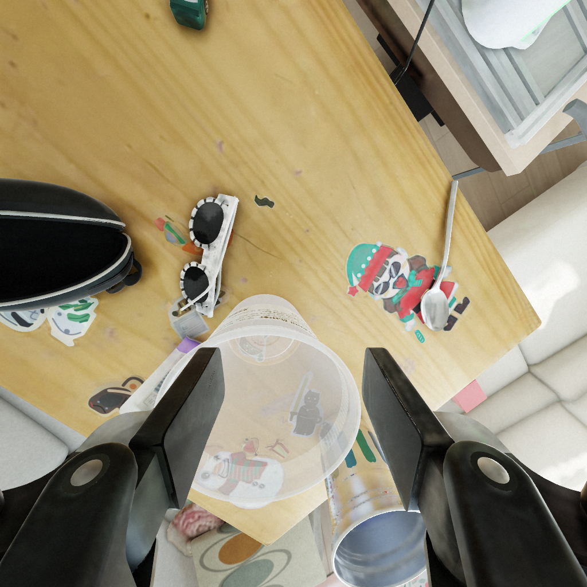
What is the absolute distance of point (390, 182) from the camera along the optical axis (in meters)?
0.240

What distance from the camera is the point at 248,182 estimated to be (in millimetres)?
227

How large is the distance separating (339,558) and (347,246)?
290 millimetres

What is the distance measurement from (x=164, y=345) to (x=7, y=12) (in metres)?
0.297

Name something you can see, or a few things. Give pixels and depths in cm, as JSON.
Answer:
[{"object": "white sunglasses", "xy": [207, 218], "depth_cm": 21.7}, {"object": "black oval case", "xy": [44, 235], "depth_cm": 21.4}, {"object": "silver spoon", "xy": [436, 312], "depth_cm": 27.6}]

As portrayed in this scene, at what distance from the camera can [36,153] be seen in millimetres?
203

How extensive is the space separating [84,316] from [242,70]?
0.283m

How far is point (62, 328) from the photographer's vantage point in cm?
24.1

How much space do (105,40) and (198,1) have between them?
3.31 inches

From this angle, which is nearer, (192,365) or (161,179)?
(192,365)

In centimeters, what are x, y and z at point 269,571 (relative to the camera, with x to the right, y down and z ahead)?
(-8.9, 103.8, 86.4)

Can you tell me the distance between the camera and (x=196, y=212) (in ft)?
0.730

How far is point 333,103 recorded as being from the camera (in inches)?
8.59

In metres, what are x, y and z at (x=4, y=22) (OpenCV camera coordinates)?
(-0.226, -0.212, 0.181)

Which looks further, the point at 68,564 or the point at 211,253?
the point at 211,253

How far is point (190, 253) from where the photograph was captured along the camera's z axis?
237mm

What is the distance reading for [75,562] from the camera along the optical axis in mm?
27

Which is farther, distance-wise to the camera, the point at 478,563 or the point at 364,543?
the point at 364,543
